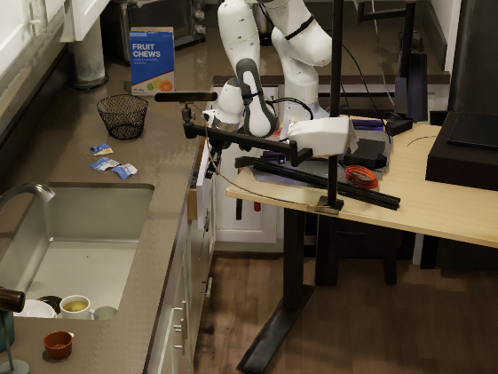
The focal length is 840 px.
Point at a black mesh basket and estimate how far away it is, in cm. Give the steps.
Position in the image: (107, 125)
Opposite edges: (105, 125), (146, 114)
Size in pixels = sqrt((146 - 105)**2 + (125 - 114)**2) = 42 px
Real size ~ 15.6 cm
Depth = focal length * real size / size in pixels = 840 * 15.6 / 42 = 312.0 cm
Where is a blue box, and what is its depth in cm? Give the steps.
Position in the image: (153, 49)
Opposite edges: (130, 62), (174, 60)
Size in pixels = sqrt((174 - 130)**2 + (62 - 60)**2) = 44 px
Real size ~ 17.1 cm
Depth = focal length * real size / size in pixels = 840 * 17.1 / 44 = 326.5 cm
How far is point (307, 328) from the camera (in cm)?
344.6
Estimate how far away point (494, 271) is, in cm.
370.5
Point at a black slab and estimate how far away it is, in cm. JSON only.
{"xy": [486, 133], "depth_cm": 267.9}
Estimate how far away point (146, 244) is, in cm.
234.4
